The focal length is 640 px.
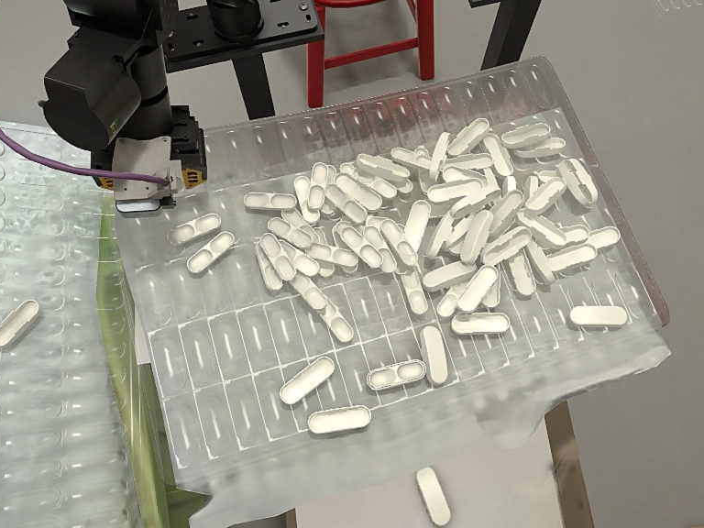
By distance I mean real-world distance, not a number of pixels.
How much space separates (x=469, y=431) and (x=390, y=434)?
0.091 metres

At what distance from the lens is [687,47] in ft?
5.164

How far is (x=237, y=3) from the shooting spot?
74.1cm

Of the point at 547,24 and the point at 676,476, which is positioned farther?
the point at 547,24

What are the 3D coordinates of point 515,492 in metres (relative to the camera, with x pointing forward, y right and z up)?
(0.749, 0.195, -0.272)

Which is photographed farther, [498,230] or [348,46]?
[348,46]

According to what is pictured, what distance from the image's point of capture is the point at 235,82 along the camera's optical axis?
1.539 metres

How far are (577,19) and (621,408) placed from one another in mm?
977

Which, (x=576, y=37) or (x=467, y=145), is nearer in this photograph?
(x=467, y=145)

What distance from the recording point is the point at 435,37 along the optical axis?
1.583 m

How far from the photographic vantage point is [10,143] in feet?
1.829

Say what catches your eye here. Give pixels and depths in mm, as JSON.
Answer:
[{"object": "white insert", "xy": [284, 229], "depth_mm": 767}, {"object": "white case", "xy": [437, 363], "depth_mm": 721}, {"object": "white shell", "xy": [496, 149], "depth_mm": 820}]

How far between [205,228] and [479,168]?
340mm

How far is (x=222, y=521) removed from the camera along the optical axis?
674mm

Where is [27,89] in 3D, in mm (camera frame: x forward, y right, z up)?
(1534, -744, 403)

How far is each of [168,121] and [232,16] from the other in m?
0.205

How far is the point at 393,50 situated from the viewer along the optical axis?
1434 mm

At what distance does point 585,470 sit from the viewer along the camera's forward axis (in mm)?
1240
